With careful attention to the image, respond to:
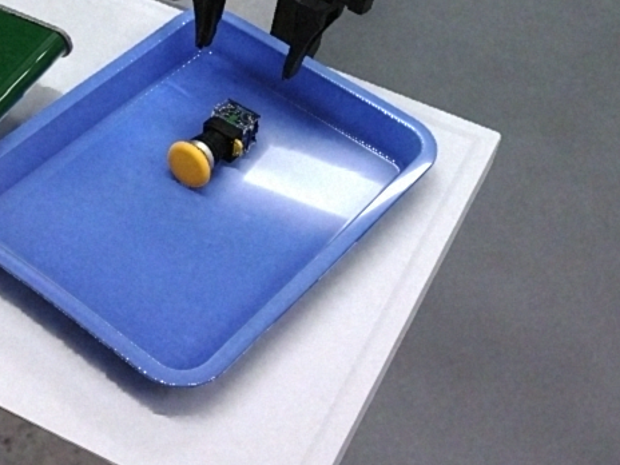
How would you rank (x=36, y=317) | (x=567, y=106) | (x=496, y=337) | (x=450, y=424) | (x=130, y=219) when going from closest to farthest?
1. (x=36, y=317)
2. (x=130, y=219)
3. (x=450, y=424)
4. (x=496, y=337)
5. (x=567, y=106)

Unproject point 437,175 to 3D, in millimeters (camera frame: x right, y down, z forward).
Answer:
(100, -45, 976)

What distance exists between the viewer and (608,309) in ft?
6.201

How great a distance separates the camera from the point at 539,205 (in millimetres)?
2015

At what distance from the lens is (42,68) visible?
910 mm

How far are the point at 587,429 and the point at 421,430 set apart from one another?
0.768 feet

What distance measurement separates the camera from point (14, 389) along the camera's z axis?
797 mm

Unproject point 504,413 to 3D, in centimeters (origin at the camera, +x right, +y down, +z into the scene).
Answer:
(27.0, 25.2, 174.1)

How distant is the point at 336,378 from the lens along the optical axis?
83.7 centimetres

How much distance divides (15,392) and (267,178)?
0.264m

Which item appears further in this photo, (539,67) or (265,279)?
(539,67)

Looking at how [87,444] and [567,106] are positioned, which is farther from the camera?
[567,106]

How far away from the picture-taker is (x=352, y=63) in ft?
7.175

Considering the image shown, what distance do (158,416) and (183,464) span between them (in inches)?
1.53

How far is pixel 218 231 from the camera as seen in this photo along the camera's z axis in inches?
35.58

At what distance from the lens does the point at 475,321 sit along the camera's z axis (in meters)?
1.842

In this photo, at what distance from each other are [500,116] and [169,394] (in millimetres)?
1430
